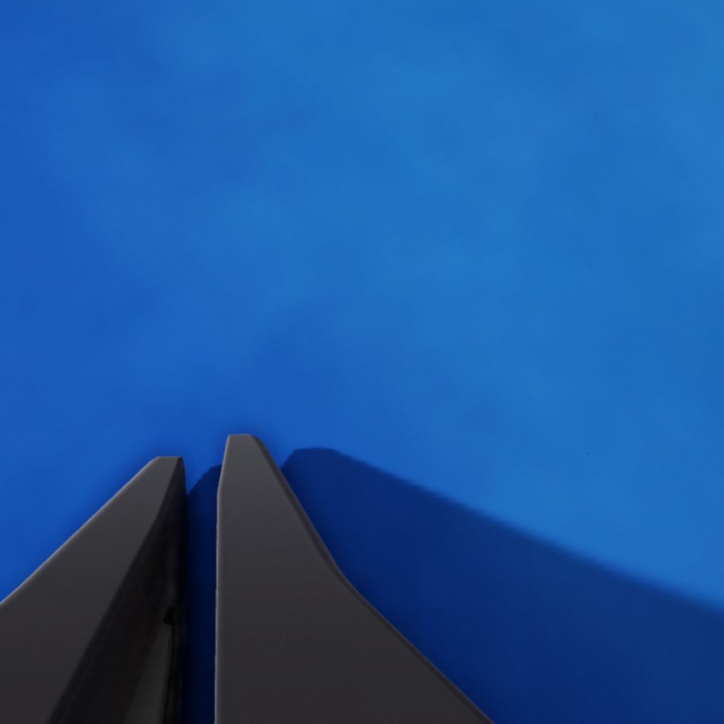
[INFO] wrist image vertical delta from the tool axis to the point at x=601, y=257: Up 18 mm
[INFO] side shift to align with the point at x=303, y=332: Right 10 mm
[INFO] the point at x=601, y=257 lateral displacement from the fingertips: Right 45 mm
[INFO] the point at x=601, y=257 approach depth from fingertips: 21 mm
[INFO] Cam view up-or-down from the tool axis for the point at x=303, y=332: Up
